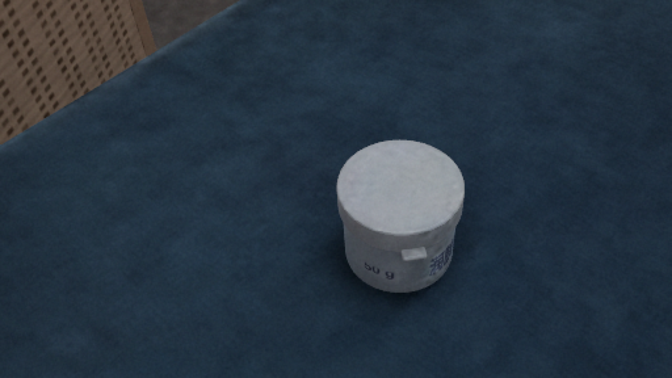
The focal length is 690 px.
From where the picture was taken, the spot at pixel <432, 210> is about 27.7 centimetres away.
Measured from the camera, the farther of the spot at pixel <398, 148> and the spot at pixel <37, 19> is the spot at pixel <37, 19>.
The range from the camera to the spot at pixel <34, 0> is 85.0 centimetres.
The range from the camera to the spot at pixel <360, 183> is 28.9 centimetres.
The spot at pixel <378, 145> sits 30.3 centimetres from the camera.
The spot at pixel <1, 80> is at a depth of 82.1 centimetres.
